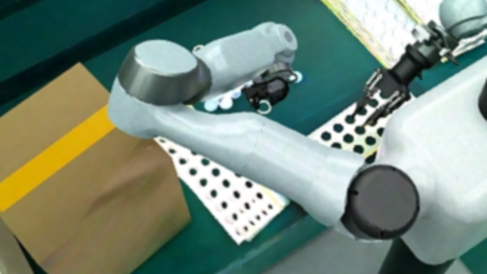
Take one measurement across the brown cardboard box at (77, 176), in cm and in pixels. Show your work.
True size ≈ 39.5 cm
Edge pixels: (20, 103), (144, 261)
Size in the image = sqrt((144 - 20)^2 + (261 - 103)^2) = 201 px
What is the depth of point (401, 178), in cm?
86.9
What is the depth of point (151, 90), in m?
0.84
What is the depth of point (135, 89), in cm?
84.1
